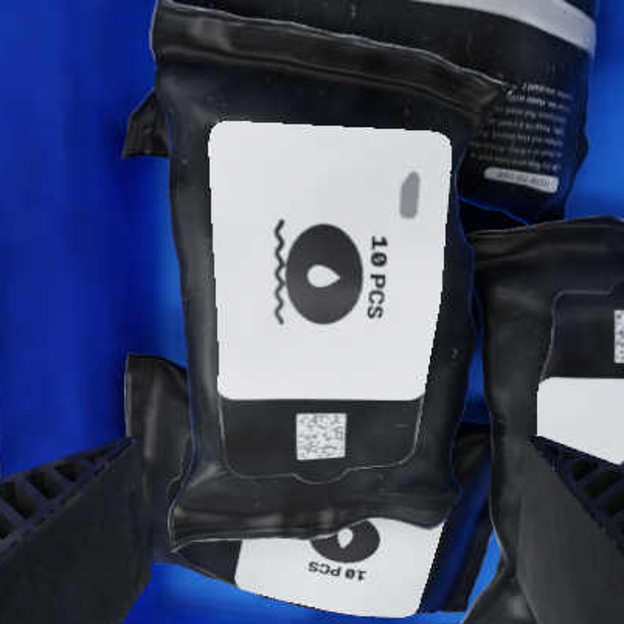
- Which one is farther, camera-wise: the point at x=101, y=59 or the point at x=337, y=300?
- The point at x=101, y=59.
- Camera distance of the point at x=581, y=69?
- Around 13.4 centimeters.
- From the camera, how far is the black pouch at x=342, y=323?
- Around 12.2 centimeters.
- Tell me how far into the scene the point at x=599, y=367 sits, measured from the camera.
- Around 13.1 centimeters.
